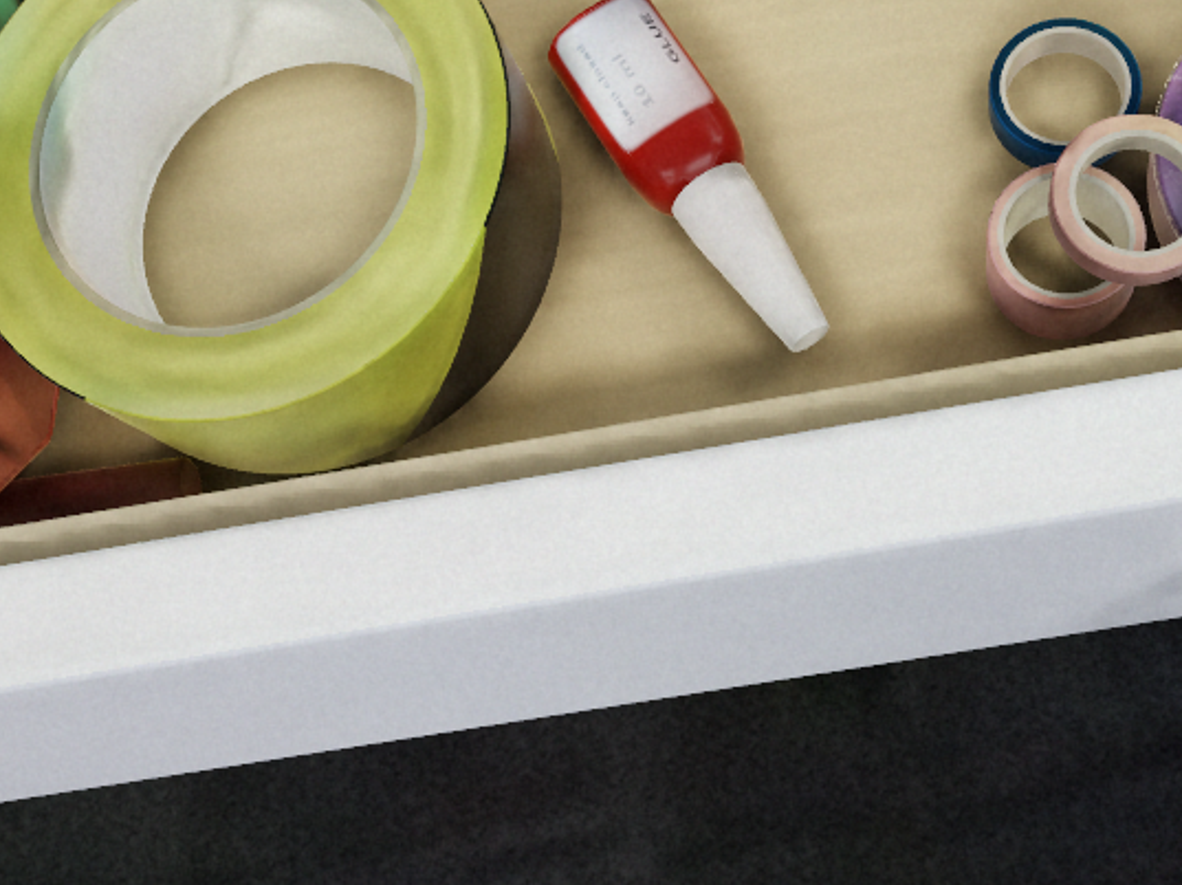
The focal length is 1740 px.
The span of the red glue bottle at x=696, y=133 from edge to edge is two centimetres.
Based on the photo, the length of the red glue bottle at x=696, y=133 is estimated at nine centimetres.
The Euclidean distance from the yellow green tape at x=126, y=12 to the small pale pink tape at x=1169, y=260 measures twenty-two centimetres.
